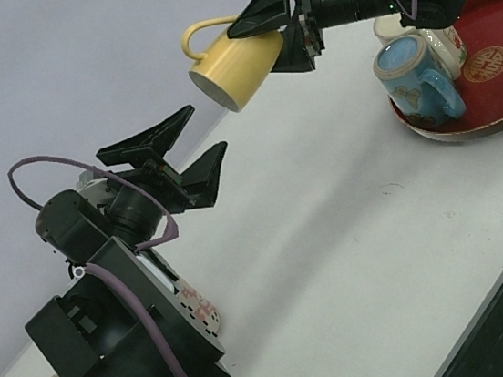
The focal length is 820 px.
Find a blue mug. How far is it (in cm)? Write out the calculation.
Position in the image: (425, 76)
Endpoints: (390, 41), (442, 122)
Size in the image = √((442 − 390)² + (122 − 41)²) = 96 px
True size ≈ 13.8 cm
Depth = focal length × true size / size in the image = 820 × 13.8 / 96 = 117.9 cm
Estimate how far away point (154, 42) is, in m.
1.439
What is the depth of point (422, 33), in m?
1.179
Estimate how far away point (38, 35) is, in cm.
131.6
